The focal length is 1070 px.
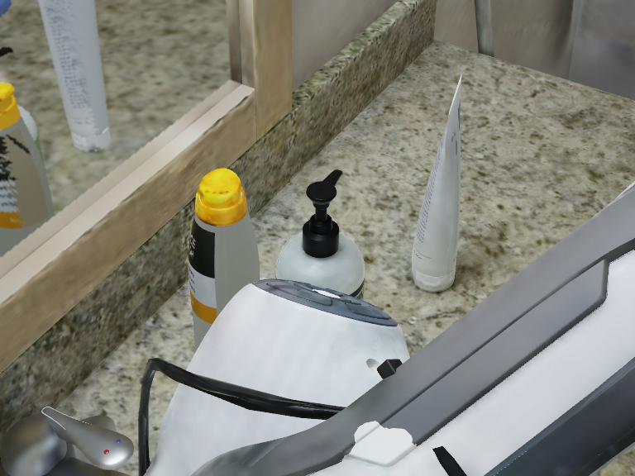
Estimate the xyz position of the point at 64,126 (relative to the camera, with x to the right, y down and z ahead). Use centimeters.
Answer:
(-17.7, -7.8, 75.0)

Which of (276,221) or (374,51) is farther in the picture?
(374,51)

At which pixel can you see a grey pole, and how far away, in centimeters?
[483, 29], 123.2 centimeters

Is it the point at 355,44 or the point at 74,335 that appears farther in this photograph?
the point at 355,44

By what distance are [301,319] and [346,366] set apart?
2.7cm

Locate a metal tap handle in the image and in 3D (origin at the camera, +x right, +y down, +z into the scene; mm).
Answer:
(106, 448), at (-130, 129, 659)

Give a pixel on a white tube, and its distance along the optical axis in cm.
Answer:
(437, 228), 88.7 cm

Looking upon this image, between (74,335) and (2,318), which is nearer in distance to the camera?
(2,318)

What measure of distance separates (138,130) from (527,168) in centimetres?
43.0

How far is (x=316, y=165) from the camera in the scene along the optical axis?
108.1 cm

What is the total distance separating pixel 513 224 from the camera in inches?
39.95

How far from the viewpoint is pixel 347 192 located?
104.8 cm

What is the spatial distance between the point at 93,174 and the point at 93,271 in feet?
0.243

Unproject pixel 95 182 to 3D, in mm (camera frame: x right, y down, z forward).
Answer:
(-166, -42, 804)

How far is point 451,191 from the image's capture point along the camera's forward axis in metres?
0.865

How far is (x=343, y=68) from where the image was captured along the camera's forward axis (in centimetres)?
107.7

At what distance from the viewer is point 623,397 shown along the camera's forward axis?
0.311m

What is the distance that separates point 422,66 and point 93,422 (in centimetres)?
60.7

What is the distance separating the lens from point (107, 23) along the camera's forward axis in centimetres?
75.1

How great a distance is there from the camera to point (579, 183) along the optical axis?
1.064m
